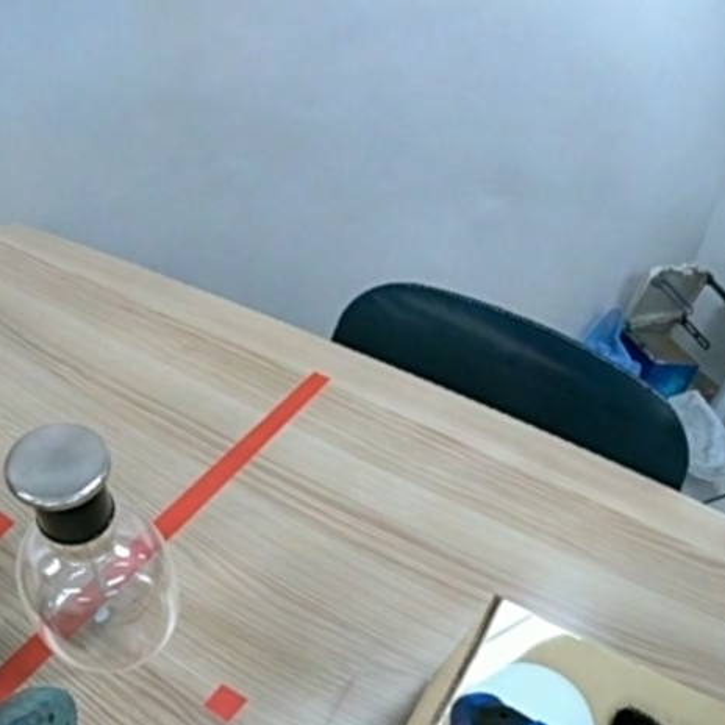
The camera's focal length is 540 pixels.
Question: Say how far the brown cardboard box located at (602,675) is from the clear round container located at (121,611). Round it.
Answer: 10 in

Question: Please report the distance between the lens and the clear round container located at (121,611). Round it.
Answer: 9 in

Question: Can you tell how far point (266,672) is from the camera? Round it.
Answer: 11 in

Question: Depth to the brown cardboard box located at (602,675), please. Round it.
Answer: 8 in

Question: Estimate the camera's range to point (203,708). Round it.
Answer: 10 in

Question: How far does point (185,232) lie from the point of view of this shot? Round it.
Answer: 38 in

